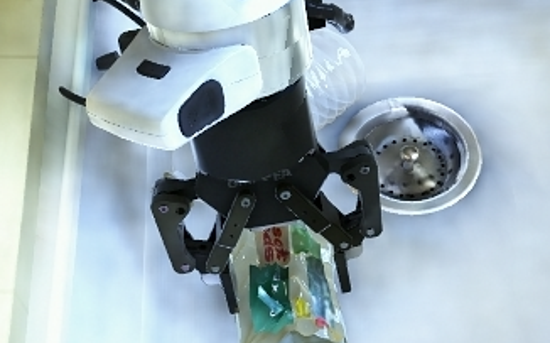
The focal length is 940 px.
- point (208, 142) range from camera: 0.531 m
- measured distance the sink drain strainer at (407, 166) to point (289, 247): 0.145 m
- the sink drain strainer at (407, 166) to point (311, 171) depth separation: 0.168 m
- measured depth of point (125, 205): 0.611 m
